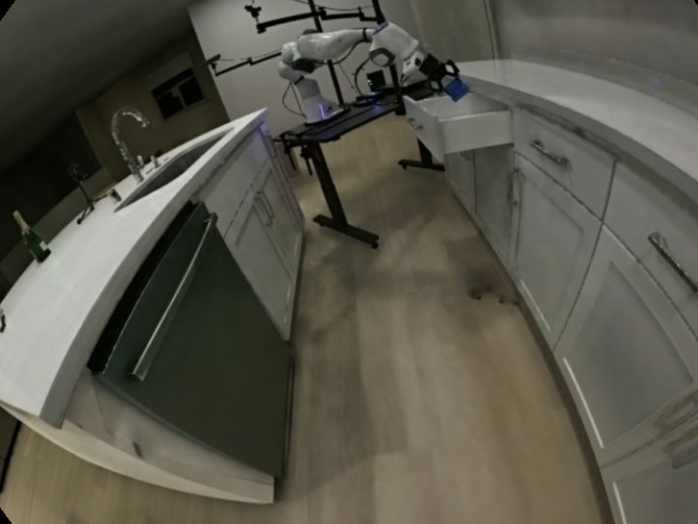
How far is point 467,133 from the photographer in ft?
2.924

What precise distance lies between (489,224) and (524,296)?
1.438ft

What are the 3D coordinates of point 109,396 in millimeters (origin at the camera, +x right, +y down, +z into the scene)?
(-453, 251, 388)

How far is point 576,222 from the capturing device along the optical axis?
638 millimetres

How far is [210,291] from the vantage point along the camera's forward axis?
77.3cm

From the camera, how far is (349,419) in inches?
41.20

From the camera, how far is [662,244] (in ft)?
1.091

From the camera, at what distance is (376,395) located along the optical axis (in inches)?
43.25

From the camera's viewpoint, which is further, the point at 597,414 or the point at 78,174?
the point at 78,174

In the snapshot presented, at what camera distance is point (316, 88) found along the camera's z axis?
4.555 feet

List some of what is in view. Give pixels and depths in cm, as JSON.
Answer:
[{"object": "drawer", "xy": [563, 154], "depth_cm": 61.0}, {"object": "dishwasher door", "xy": [186, 347], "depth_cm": 61.5}, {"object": "cupboard door", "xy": [567, 243], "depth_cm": 71.5}, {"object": "cabinet door", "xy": [280, 215], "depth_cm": 162.5}]

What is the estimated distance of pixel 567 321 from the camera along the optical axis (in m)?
0.764

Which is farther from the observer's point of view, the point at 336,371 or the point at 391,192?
the point at 391,192

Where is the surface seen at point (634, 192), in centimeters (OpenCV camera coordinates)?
(57.6, -14.3, 39.0)

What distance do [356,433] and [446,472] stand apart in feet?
1.221

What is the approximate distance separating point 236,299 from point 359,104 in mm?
1382

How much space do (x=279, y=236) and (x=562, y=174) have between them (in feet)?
4.250

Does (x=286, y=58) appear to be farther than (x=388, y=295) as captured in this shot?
No
